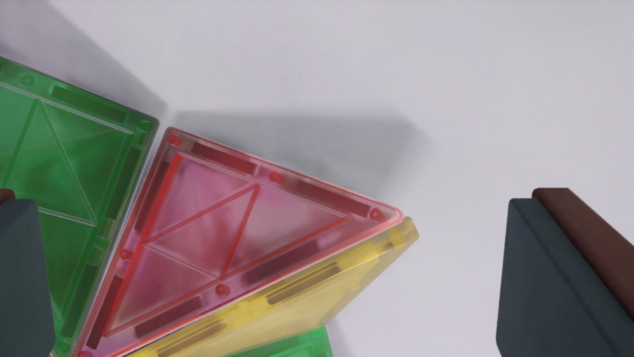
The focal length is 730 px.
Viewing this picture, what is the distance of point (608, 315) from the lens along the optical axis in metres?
0.059

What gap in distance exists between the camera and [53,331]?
8.9 cm

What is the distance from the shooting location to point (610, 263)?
0.215ft

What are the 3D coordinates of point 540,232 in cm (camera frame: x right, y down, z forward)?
(2.3, 0.5, 7.4)

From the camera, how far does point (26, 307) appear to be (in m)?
0.081

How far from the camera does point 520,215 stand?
0.259 ft

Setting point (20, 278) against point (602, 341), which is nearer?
point (602, 341)

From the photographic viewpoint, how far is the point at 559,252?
7.0cm

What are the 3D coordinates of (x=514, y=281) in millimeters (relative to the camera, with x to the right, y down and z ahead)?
(22, 11, 81)

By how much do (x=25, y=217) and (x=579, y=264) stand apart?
5.8cm

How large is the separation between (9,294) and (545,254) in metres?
0.055

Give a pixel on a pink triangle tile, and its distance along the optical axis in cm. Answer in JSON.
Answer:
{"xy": [197, 220], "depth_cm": 19.3}

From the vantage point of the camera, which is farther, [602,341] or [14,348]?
[14,348]

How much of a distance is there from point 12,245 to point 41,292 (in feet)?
0.033

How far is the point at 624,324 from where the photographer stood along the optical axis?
5.7 centimetres

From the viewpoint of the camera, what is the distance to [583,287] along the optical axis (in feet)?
0.207

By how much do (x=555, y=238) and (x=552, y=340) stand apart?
10 millimetres
